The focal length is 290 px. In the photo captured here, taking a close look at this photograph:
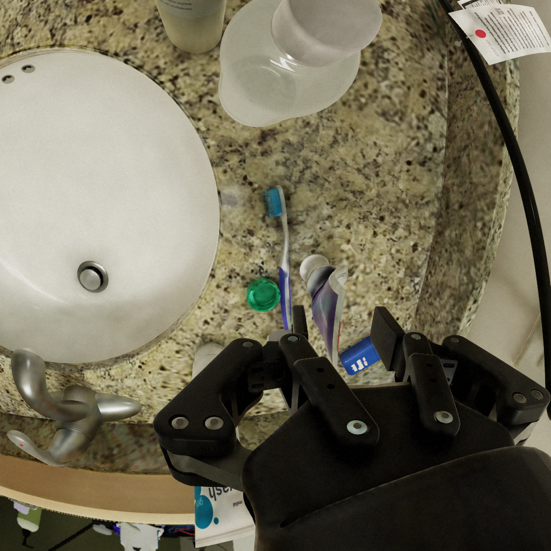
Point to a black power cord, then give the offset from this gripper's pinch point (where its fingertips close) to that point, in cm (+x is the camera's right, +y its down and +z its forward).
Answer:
[542, 256], offset (10.0, -3.5, -6.4)

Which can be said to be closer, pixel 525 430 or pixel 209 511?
pixel 525 430

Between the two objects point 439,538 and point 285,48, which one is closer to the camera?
point 439,538

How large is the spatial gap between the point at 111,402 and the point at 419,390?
0.35m

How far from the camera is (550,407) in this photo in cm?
9.4

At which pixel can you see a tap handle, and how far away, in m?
(59, 449), 0.200 m

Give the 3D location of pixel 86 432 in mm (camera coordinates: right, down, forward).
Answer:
(-219, 183, 245)

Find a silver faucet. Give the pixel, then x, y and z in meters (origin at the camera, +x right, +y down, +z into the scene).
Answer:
[78, 412], at (-0.226, 0.157, 0.247)

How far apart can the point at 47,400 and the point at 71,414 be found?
0.154 ft

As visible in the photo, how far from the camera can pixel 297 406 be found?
3.72 inches

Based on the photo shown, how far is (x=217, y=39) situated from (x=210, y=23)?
0.04 metres

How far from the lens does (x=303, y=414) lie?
3.06 inches

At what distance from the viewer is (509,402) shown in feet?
0.22

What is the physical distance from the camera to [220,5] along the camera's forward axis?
103 millimetres

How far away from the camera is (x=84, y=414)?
25.4cm

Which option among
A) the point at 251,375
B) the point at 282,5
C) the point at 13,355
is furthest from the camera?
the point at 13,355

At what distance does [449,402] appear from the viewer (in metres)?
0.07

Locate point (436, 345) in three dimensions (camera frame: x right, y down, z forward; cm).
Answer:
(7.6, 3.3, 11.7)

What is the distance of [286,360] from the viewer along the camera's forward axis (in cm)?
10.6

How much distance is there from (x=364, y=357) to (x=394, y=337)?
0.21m
